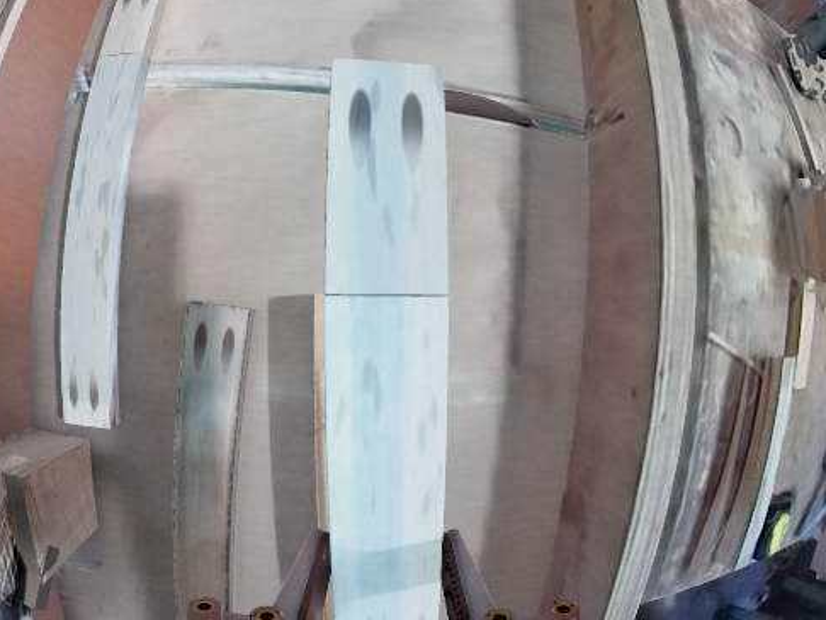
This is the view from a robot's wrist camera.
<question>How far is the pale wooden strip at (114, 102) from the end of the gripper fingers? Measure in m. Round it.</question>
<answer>0.36</answer>
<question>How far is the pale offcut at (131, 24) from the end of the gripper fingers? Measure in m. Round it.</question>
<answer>0.42</answer>
